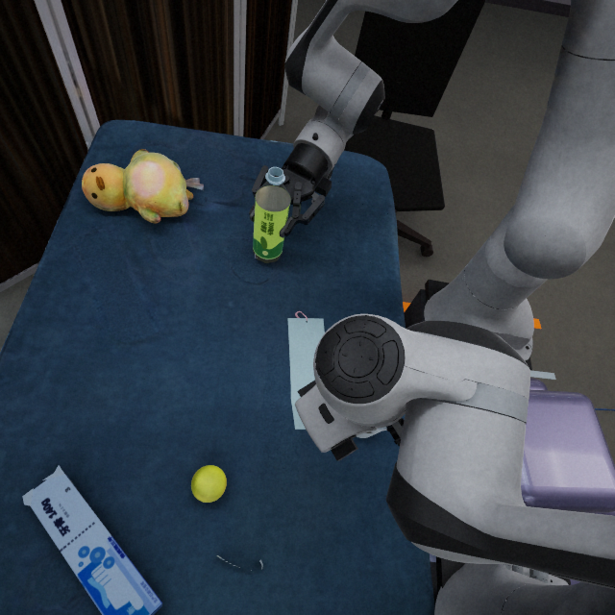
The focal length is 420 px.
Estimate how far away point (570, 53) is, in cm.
43.5
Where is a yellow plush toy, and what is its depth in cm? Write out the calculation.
Pixel: (156, 182)
Edges: (136, 210), (151, 152)
Apparent size = sqrt((151 - 136)^2 + (210 - 152)^2) = 60 px
Actual size ≈ 11.5 cm
Distance from the camera = focal length * actual size / apparent size = 420 * 11.5 / 60 = 80.5 cm
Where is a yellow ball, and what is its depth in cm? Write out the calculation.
Pixel: (213, 482)
Edges: (191, 483), (226, 483)
Apparent size = 226 - 191 = 35 px
Actual size ≈ 5.0 cm
Distance from the camera = focal length * actual size / apparent size = 420 * 5.0 / 35 = 60.0 cm
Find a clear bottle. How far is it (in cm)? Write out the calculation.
Pixel: (266, 203)
Edges: (254, 214), (288, 216)
Apparent size = sqrt((288 - 254)^2 + (216 - 214)^2) = 34 px
Actual size ≈ 5.9 cm
Distance from the camera = focal length * actual size / apparent size = 420 * 5.9 / 34 = 72.9 cm
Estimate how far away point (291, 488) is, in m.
0.659
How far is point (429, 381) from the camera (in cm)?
31.4
